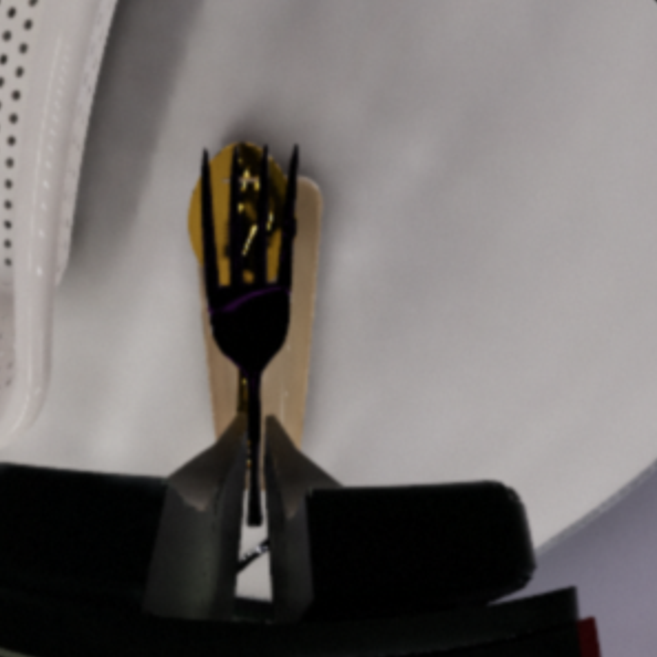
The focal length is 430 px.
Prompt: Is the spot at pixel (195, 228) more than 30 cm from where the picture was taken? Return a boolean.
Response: false

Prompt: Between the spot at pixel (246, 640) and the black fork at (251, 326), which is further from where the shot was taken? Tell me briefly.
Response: I'd go with the black fork at (251, 326).

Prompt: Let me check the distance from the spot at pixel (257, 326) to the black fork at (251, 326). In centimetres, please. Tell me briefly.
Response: Roughly 0.2 cm in a straight line.

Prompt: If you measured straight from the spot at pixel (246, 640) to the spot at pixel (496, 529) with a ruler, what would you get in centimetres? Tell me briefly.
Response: approx 2.2 cm

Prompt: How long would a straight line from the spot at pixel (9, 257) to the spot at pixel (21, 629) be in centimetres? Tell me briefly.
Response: 20.6 cm or so.

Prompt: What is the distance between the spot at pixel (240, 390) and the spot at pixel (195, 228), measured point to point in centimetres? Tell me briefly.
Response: Approximately 8.7 cm.

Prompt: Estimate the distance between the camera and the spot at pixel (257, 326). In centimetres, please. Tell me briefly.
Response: Looks like 12.1 cm.

